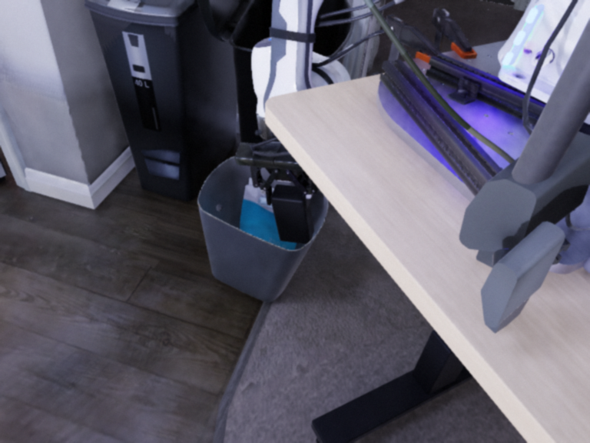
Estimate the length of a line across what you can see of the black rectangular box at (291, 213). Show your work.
Real size ≈ 8.4 cm
Edge pixels: (274, 216), (311, 211)
Size in the image = sqrt((311 - 274)^2 + (216 - 211)^2) = 37 px
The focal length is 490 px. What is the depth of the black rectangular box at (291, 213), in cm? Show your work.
Distance from the camera = focal length * real size / size in the image = 490 * 8.4 / 37 = 111.2 cm
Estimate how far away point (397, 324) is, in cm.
126.3
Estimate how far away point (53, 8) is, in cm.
111.5
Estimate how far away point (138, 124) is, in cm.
135.7
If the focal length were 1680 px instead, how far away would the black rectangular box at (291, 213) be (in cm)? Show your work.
Distance from the camera = focal length * real size / size in the image = 1680 * 8.4 / 37 = 381.4 cm
